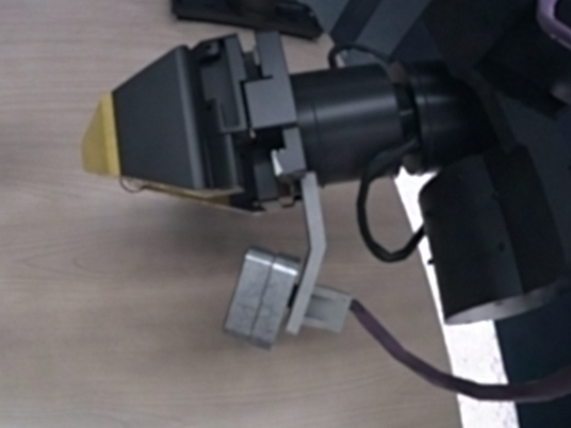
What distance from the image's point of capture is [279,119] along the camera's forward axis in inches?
6.14

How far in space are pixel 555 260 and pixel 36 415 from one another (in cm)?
28.4

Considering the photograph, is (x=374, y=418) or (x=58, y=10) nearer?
(x=374, y=418)

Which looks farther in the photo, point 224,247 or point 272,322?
point 224,247

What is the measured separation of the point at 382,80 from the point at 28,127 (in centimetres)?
28.9

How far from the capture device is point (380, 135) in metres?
0.18

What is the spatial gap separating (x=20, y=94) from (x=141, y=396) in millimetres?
285

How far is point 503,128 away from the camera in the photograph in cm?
14.6

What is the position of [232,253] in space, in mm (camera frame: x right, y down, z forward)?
(-41, 31, 330)

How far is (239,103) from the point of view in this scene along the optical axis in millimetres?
157

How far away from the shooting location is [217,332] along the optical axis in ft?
0.96

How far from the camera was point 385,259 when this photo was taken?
204 mm

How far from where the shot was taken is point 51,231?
275 mm

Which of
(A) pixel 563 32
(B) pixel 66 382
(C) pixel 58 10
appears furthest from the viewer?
(C) pixel 58 10

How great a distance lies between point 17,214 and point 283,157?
225 millimetres

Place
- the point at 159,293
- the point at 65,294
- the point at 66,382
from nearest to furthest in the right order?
the point at 66,382, the point at 65,294, the point at 159,293

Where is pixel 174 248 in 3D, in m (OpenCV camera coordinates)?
(-0.083, 0.026, 0.311)

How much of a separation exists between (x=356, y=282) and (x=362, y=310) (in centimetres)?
15.4

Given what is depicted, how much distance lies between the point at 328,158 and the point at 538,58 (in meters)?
0.10

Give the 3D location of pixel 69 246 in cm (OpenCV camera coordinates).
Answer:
(-15.4, 2.2, 27.6)

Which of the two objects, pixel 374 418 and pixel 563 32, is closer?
pixel 563 32

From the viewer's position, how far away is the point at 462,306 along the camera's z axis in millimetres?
153

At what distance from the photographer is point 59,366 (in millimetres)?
233
